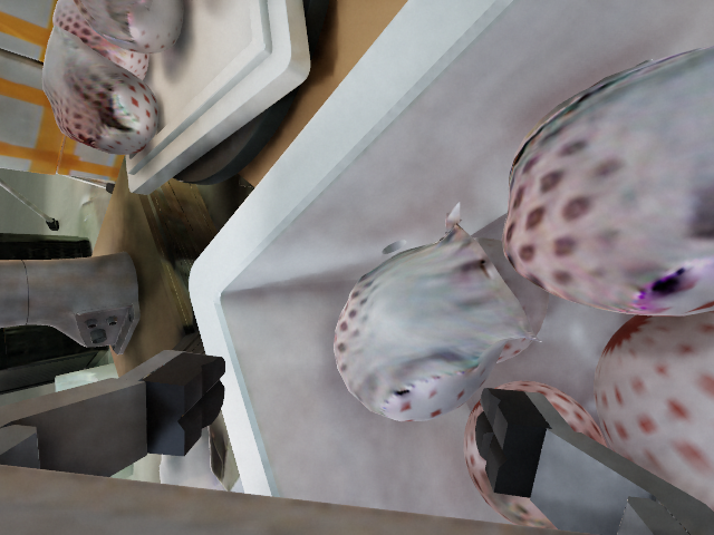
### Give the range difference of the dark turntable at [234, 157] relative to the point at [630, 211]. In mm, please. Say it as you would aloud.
two hundred fifty-six millimetres

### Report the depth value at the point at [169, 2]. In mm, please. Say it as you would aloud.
three hundred eleven millimetres

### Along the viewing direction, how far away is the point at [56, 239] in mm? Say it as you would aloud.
one thousand three hundred forty-five millimetres

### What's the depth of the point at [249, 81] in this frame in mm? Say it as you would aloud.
two hundred sixty-four millimetres

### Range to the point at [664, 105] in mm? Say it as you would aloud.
sixty-one millimetres

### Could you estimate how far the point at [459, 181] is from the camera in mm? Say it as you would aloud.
one hundred thirteen millimetres

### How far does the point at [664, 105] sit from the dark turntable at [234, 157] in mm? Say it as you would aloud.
three hundred twenty-two millimetres

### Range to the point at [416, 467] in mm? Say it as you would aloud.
one hundred forty-four millimetres

